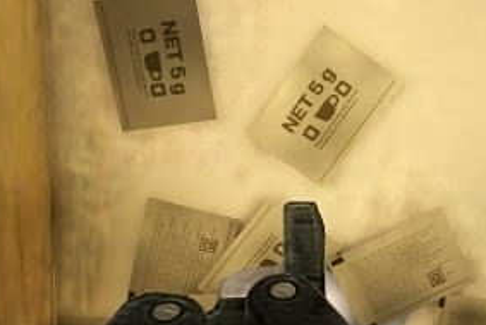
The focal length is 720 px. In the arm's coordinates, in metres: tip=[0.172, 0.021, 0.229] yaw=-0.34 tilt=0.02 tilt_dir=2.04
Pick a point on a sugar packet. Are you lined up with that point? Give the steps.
Sugar packet: at (344, 107)
Going straight down, the gripper lands at: (367, 74)
Error right in the image ≈ -0.010 m
Error up in the image ≈ -0.016 m
Image right, in the arm's axes = (cos(yaw), sin(yaw)) = (cos(-0.34), sin(-0.34)) = (0.943, -0.333)
Image up, in the arm's axes = (-sin(yaw), cos(yaw)) = (0.333, 0.943)
Move = error right × image right + error up × image up = -0.010 × (0.943, -0.333) + (-0.016) × (0.333, 0.943) = (-0.015, -0.012) m
New position = tip + move = (0.172, 0.021) + (-0.015, -0.012) = (0.157, 0.009) m
Distance to move = √((-0.015)² + (-0.012)²) = 0.019 m
Lined up (within 0.02 m)? 0.019 < 0.02, so yes
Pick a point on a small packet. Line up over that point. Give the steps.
Small packet: at (165, 250)
Going straight down, the gripper lands at: (367, 74)
Error right in the image ≈ -0.097 m
Error up in the image ≈ -0.089 m
Image right, in the arm's axes = (cos(yaw), sin(yaw)) = (cos(-0.34), sin(-0.34)) = (0.943, -0.333)
Image up, in the arm's axes = (-sin(yaw), cos(yaw)) = (0.333, 0.943)
Move = error right × image right + error up × image up = -0.097 × (0.943, -0.333) + (-0.089) × (0.333, 0.943) = (-0.121, -0.052) m
New position = tip + move = (0.172, 0.021) + (-0.121, -0.052) = (0.051, -0.031) m
Distance to move = √((-0.121)² + (-0.052)²) = 0.132 m
Lined up already (within 0.02 m)? 0.132 ≥ 0.02, so no
